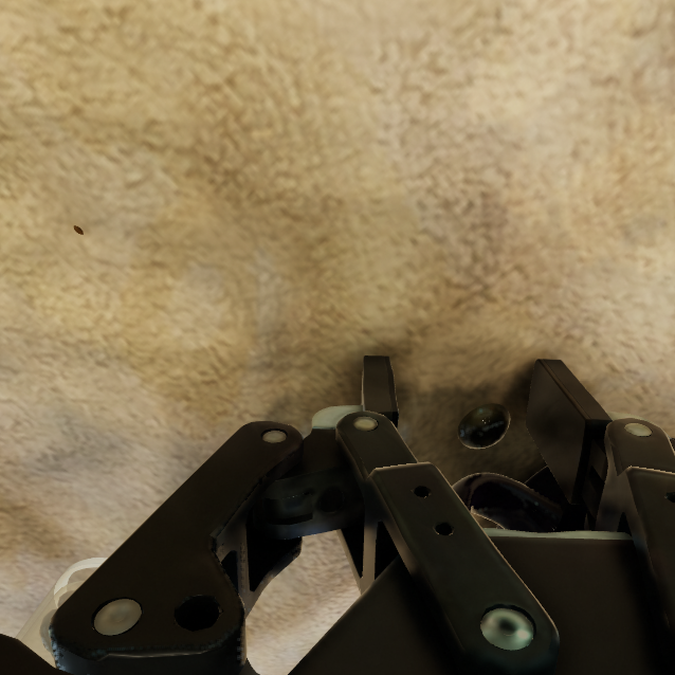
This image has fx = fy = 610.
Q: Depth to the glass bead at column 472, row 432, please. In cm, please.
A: 17.3 cm
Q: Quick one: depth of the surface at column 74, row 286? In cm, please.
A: 15.5 cm
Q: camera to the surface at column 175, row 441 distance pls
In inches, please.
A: 7.2 in
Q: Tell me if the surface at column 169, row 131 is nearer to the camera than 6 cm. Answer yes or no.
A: No
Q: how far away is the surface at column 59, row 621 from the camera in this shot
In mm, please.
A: 74 mm
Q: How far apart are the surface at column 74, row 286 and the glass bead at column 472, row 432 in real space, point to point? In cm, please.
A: 11.5 cm
